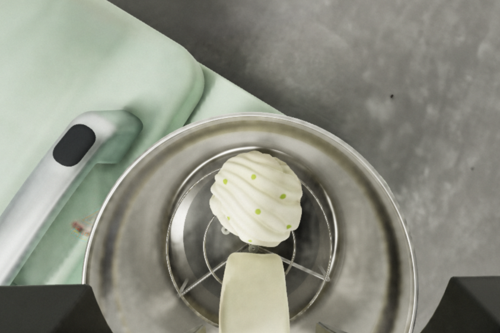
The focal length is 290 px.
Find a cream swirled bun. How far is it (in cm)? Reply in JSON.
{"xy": [271, 204], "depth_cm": 15.7}
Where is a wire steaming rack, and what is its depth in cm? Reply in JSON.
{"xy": [179, 294], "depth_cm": 18.3}
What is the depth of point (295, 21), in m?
0.29
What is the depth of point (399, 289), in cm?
14.5
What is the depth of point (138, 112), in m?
0.19
